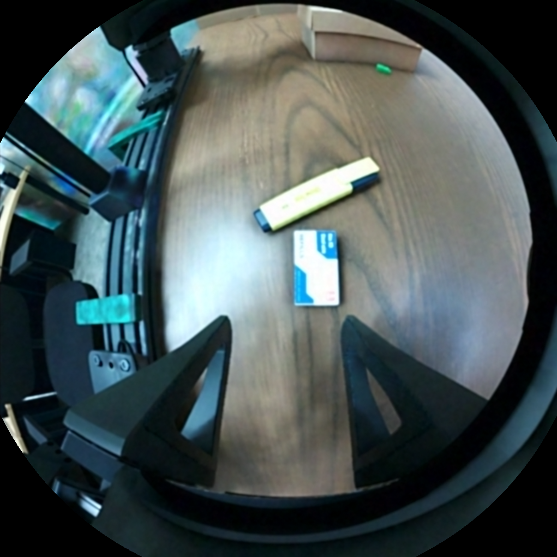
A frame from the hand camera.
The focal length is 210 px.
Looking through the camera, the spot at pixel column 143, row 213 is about 0.166 m away.
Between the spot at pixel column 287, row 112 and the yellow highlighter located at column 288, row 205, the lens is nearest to the yellow highlighter located at column 288, row 205.
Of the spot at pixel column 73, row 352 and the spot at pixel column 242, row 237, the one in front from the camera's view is the spot at pixel column 242, row 237.
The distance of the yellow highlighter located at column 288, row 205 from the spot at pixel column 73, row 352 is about 0.829 m.
